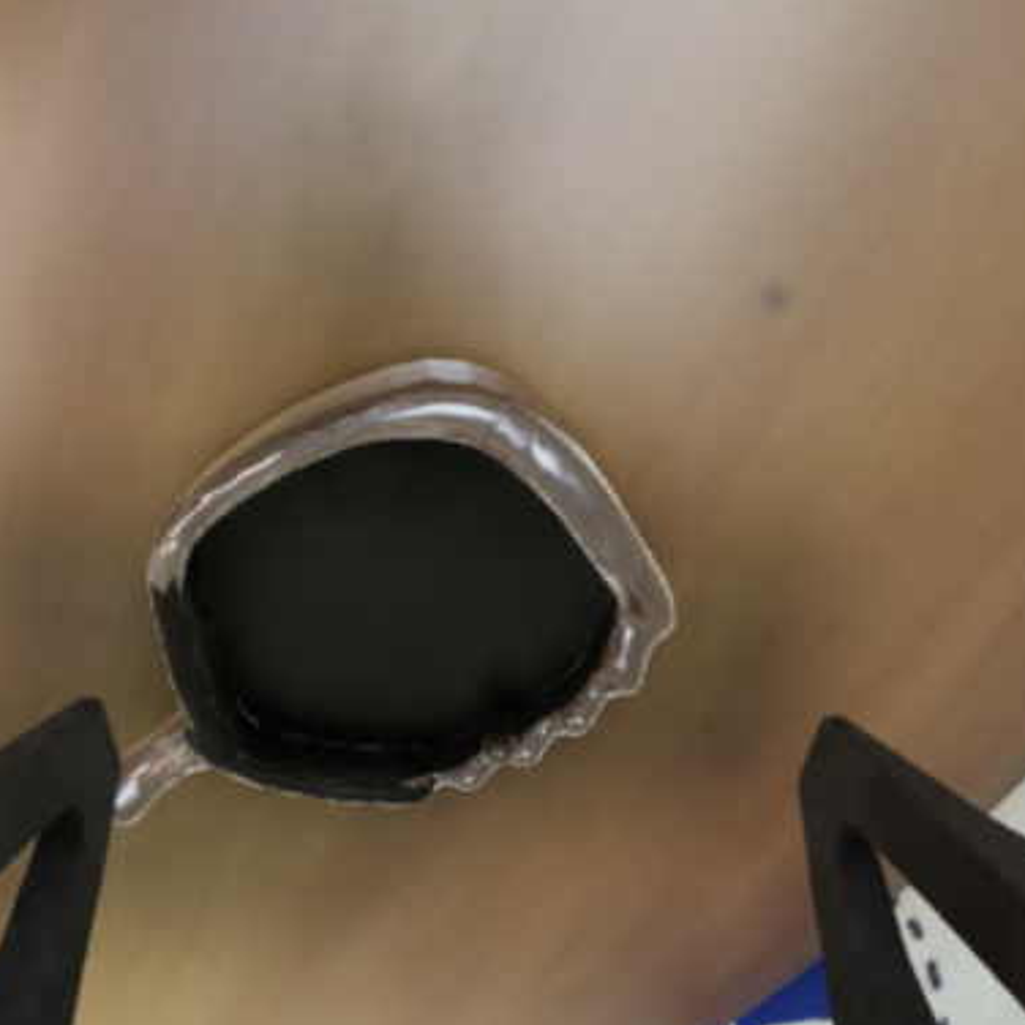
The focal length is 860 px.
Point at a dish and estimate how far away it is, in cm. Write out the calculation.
Position in the image: (323, 595)
Edges: (150, 600), (656, 564)
Size in the image = sqrt((656 - 150)^2 + (600 - 564)^2) = 507 px
Real size ≈ 7.1 cm
Depth = focal length * real size / size in the image = 860 * 7.1 / 507 = 12.0 cm
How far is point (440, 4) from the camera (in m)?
0.091
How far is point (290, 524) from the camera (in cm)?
12.0
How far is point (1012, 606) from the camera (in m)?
0.145
